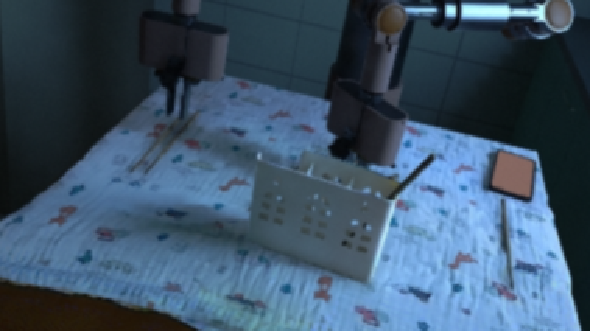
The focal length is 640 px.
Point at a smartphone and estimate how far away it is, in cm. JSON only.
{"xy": [512, 179], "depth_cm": 120.4}
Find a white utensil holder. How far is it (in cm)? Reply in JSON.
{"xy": [266, 221], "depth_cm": 90.2}
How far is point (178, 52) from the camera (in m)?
1.034
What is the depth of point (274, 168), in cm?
86.0
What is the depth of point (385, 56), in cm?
95.0
